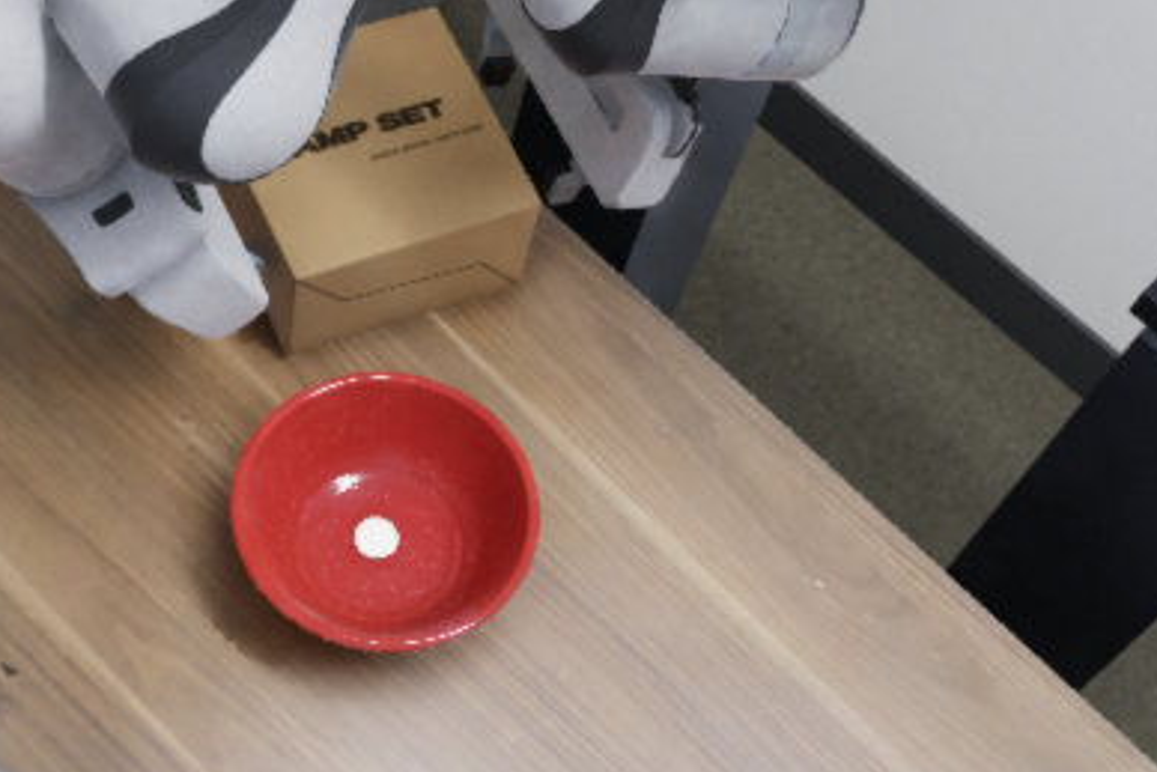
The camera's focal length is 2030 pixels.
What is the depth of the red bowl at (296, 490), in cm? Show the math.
Actual size ≈ 16.3 cm
Edges: (229, 512), (538, 512)
Size in the image = 538 − 229 = 309 px
Distance = focal length × actual size / size in the image = 2030 × 16.3 / 309 = 107.1 cm
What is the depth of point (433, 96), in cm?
117.8
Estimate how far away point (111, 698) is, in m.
1.046
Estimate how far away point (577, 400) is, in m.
1.197
